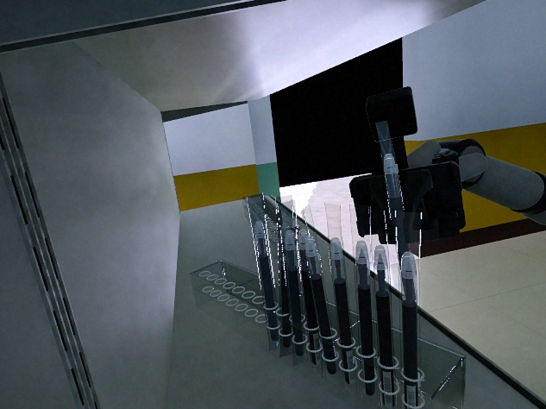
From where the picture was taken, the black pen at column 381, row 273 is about 22.0 centimeters away.
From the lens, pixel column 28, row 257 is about 11.2 centimeters away.
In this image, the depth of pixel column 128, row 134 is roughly 35.4 centimeters.
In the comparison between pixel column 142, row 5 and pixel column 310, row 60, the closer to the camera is pixel column 142, row 5.
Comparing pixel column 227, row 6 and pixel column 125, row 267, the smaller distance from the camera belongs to pixel column 227, row 6.
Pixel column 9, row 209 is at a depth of 10.5 centimeters.
